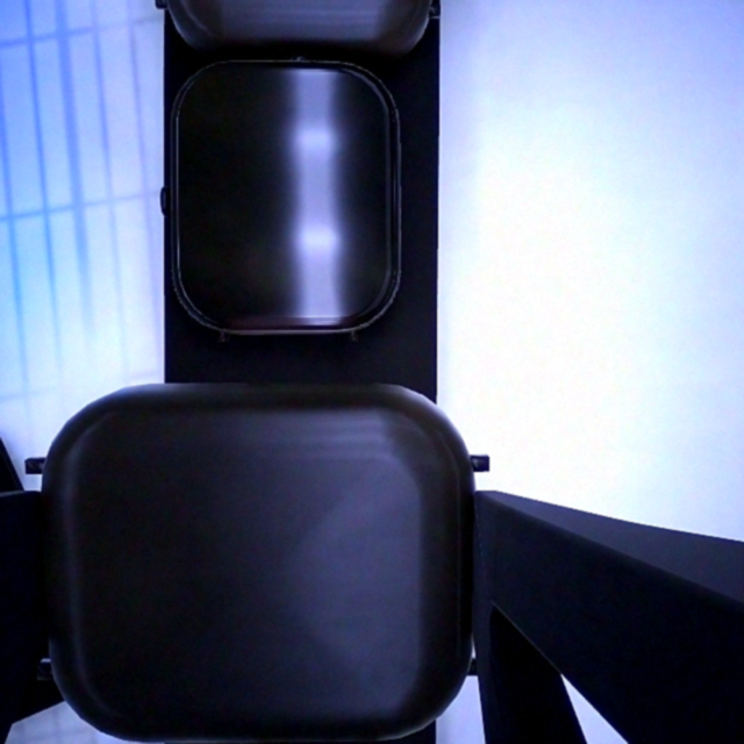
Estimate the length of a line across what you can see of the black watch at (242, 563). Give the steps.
Physical size ≈ 4.6 cm
Endpoints: (44, 563), (473, 563)
Size in pixels = 473 − 44 = 429 px
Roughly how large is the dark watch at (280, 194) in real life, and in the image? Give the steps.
Physical size ≈ 4.8 cm
Endpoints: (280, 60), (280, 333)
Size in pixels = 333 − 60 = 273 px
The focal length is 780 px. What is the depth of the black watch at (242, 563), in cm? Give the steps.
Depth = focal length × physical size / size in pixels = 780 × 4.6 / 429 = 8.4 cm
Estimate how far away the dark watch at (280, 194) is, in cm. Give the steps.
Depth = focal length × physical size / size in pixels = 780 × 4.8 / 273 = 13.7 cm
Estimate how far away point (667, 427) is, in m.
0.155
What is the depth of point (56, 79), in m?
0.153
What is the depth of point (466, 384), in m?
0.155
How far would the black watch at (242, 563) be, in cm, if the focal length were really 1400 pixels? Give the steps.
Depth = focal length × physical size / size in pixels = 1400 × 4.6 / 429 = 15.0 cm
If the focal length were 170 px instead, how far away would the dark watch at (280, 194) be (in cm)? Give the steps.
Depth = focal length × physical size / size in pixels = 170 × 4.8 / 273 = 3.0 cm
